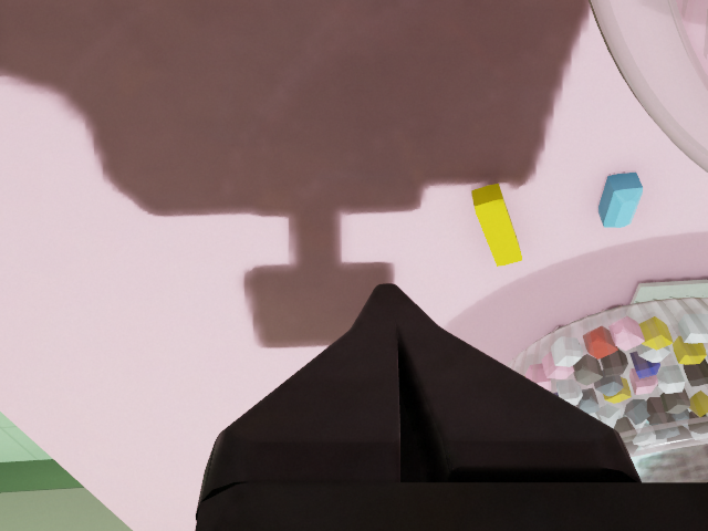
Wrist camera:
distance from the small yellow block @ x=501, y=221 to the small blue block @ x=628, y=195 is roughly 33 mm
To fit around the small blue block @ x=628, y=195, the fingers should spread 11 mm.
